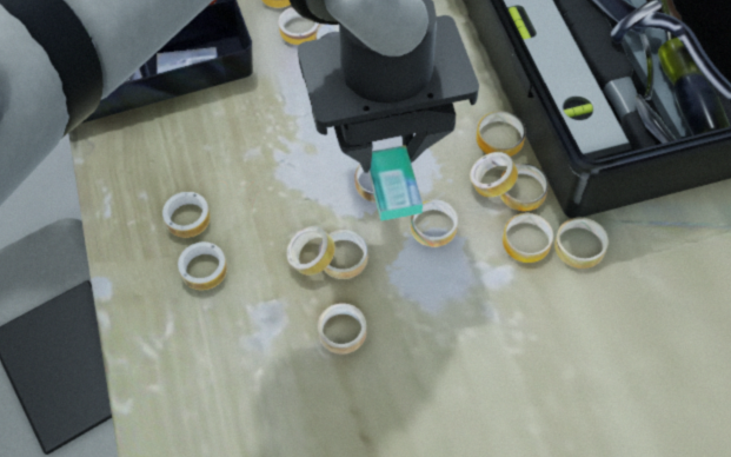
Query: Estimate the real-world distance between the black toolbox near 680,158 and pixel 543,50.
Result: Approximately 16.1 cm
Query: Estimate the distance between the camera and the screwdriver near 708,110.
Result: Approximately 69.4 cm
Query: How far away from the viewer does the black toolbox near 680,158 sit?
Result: Approximately 66.6 cm
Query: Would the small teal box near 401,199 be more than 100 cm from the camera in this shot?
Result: No
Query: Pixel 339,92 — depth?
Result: Approximately 55.3 cm
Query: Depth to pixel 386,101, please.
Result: Approximately 54.8 cm
